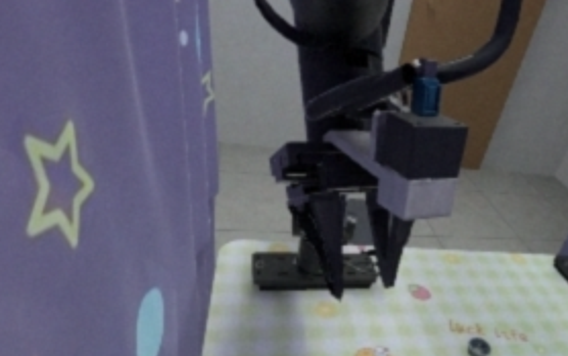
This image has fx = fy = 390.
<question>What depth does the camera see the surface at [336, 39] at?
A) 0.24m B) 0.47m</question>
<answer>A</answer>
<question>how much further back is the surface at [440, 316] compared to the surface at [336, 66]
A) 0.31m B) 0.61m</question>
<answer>A</answer>
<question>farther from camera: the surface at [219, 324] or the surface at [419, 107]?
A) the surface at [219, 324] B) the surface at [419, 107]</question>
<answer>A</answer>
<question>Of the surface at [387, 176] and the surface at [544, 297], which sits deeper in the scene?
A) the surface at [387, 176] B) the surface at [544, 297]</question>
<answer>B</answer>
